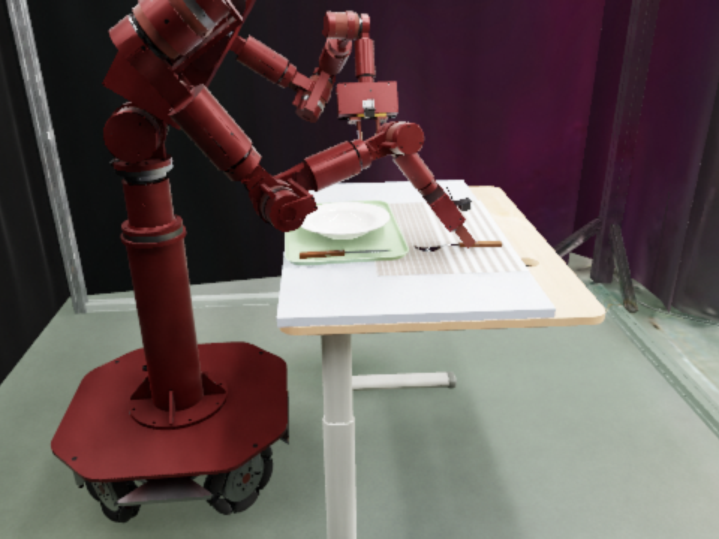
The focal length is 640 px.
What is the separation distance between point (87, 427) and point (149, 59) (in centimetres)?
100.6

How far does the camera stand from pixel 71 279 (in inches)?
99.56

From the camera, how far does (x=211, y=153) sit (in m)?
1.033

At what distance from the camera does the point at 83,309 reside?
258.5 cm

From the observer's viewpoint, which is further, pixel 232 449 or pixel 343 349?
pixel 232 449

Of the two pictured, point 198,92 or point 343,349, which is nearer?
point 198,92

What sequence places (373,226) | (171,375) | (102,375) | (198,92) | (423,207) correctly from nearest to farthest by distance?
(198,92), (373,226), (171,375), (423,207), (102,375)

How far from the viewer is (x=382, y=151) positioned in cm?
123.8

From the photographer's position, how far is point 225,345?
6.281 feet

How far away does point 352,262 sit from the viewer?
1.338 metres

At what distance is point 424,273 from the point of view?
1291 mm

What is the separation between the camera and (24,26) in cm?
214.1

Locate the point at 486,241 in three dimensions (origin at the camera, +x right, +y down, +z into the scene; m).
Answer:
(0.277, -0.061, 1.409)

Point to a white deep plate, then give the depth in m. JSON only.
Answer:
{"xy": [345, 222], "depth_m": 1.540}

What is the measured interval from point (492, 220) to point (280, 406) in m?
0.706

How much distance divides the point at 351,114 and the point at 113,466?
975 millimetres

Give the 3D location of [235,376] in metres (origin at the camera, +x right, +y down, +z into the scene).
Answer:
(-0.340, 0.295, 1.762)

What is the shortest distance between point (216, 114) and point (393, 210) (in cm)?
71.3
